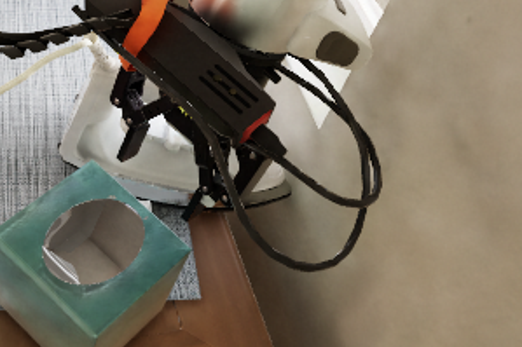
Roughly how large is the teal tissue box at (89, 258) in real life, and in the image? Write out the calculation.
Physical size ≈ 15.8 cm
Edge pixels: (21, 324), (150, 201)
Size in the image = √((150 - 21)² + (324 - 201)²) = 178 px
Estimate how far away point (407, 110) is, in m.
0.536
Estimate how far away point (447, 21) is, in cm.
48.0
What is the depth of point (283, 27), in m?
0.429
